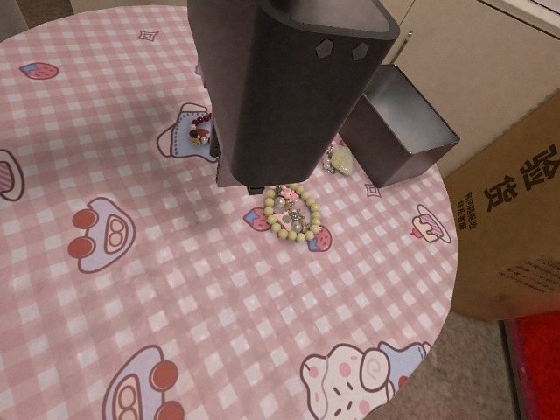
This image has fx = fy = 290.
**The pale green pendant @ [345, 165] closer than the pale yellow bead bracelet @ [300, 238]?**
No.

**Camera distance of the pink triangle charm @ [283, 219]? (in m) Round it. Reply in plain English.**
Roughly 0.30 m.

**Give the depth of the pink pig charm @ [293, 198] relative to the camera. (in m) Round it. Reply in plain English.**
Somewhere near 0.31 m.

